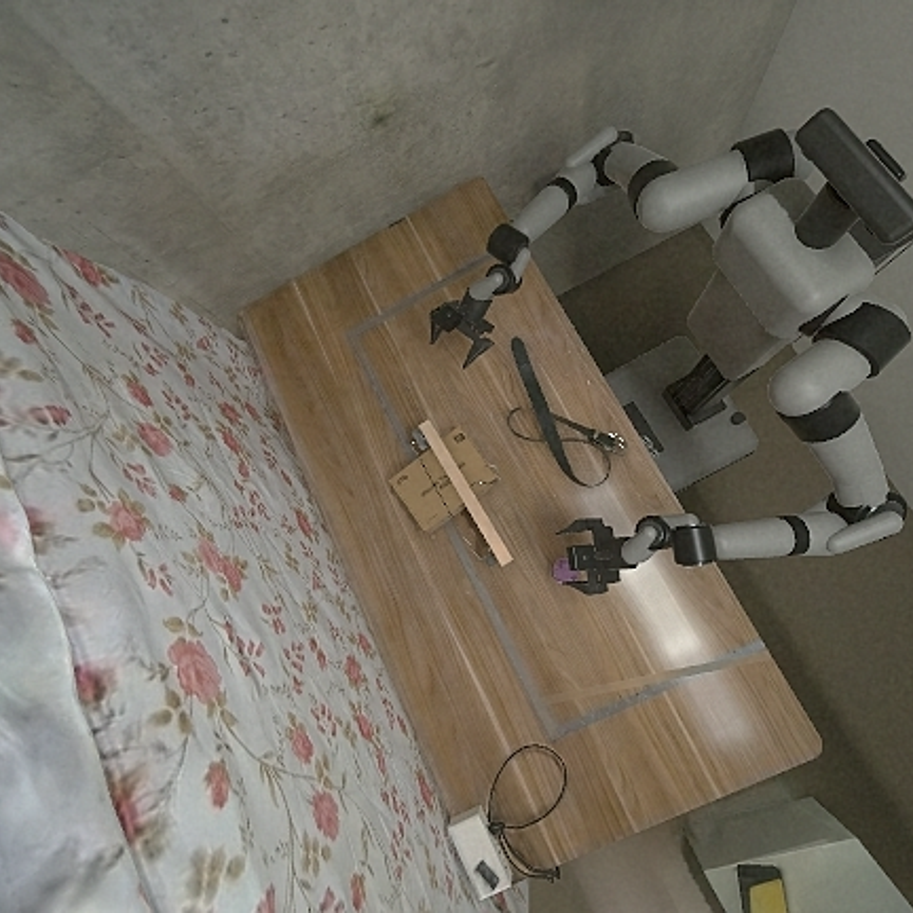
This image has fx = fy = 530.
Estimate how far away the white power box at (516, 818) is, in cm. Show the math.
Real span ≈ 21.3 cm
Edges: (450, 835), (553, 810)
Span in pixels = √((553 - 450)² + (835 - 810)²) = 106 px
Distance = focal length × real span / span in pixels = 530 × 21.3 / 106 = 106.5 cm
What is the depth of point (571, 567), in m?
0.89
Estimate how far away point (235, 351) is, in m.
1.34
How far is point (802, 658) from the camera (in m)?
1.80
